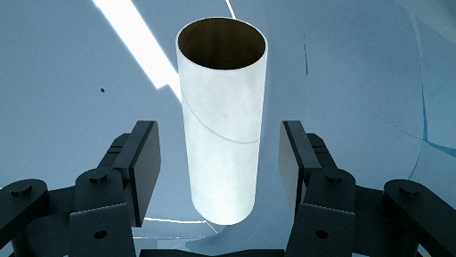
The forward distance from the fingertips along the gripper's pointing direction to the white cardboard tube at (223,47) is 6.0 cm.
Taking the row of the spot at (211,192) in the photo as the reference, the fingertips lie above it.
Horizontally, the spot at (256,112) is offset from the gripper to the right.
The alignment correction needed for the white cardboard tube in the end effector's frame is 0.1 cm right and 2.4 cm up.
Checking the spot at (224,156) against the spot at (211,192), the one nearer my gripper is the spot at (224,156).
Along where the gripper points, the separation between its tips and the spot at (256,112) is 3.0 cm.
